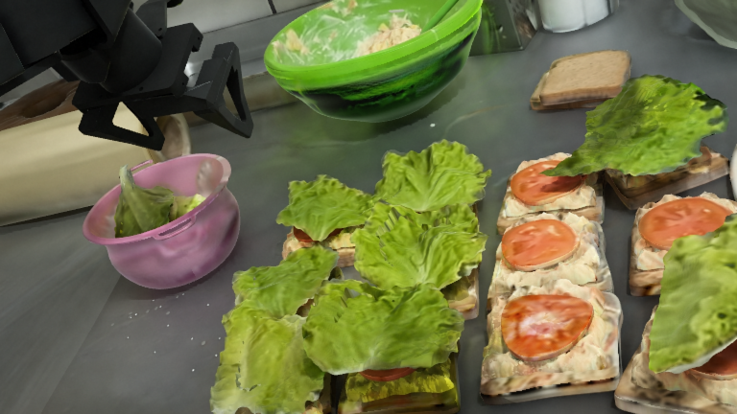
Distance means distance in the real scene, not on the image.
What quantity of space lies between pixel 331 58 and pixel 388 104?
0.19 m

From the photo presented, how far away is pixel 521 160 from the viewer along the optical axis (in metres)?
0.81

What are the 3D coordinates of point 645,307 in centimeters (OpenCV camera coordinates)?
(19.6, 7.1, 58.1)

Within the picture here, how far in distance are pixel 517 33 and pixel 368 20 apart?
0.20 meters

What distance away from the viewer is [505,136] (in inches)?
33.78

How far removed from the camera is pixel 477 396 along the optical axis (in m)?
0.56

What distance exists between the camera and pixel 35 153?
992 mm

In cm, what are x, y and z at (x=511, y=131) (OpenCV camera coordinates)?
(15.0, -7.9, 86.2)

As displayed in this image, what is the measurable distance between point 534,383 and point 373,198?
0.919ft

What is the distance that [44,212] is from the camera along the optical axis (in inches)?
41.00

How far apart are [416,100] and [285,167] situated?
0.573 ft

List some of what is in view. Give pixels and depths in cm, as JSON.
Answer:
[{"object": "tomato slice", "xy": [523, 319], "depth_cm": 57.0}, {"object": "tomato topped bread", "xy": [575, 370], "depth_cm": 53.4}]

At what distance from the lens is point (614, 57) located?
34.56 inches

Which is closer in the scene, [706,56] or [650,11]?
[706,56]

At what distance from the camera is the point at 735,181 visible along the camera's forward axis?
649 mm

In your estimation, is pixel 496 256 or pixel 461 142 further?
pixel 461 142

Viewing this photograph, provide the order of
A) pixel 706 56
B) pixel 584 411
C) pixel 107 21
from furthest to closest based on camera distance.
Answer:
pixel 706 56
pixel 107 21
pixel 584 411

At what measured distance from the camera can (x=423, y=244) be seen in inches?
26.13
